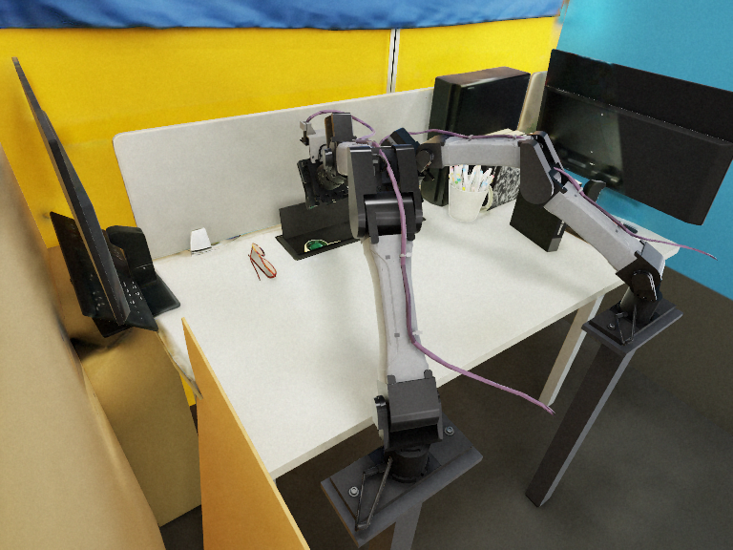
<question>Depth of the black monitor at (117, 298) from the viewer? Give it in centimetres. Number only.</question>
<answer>68.9</answer>
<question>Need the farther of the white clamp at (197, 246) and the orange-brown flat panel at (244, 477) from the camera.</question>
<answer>white clamp</answer>
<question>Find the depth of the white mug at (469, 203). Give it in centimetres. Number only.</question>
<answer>121.5</answer>
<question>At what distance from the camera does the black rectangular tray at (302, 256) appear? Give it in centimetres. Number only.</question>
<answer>108.8</answer>
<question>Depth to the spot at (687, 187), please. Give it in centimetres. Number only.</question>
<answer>104.2</answer>
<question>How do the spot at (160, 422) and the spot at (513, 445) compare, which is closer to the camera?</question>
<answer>spot at (160, 422)</answer>
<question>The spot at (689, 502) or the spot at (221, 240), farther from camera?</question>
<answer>spot at (689, 502)</answer>
